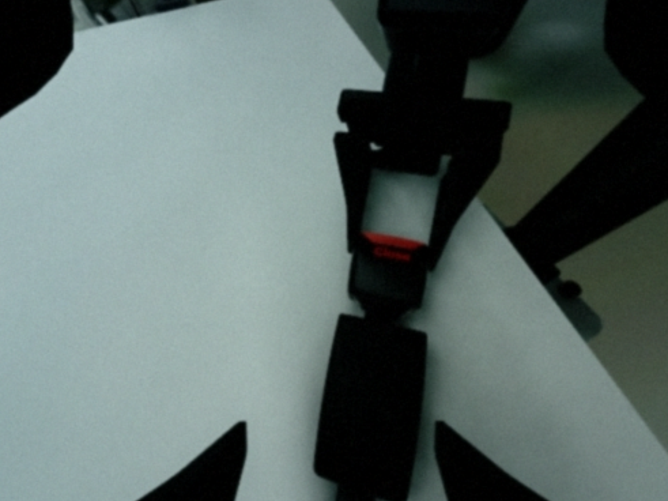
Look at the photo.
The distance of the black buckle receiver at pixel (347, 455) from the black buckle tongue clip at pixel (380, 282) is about 8.2 cm.
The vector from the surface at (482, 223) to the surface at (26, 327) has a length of 35.3 cm.
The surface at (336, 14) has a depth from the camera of 36.5 cm.
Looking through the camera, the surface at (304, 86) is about 29.3 cm away.
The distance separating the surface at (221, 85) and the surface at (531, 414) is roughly 43.2 cm.
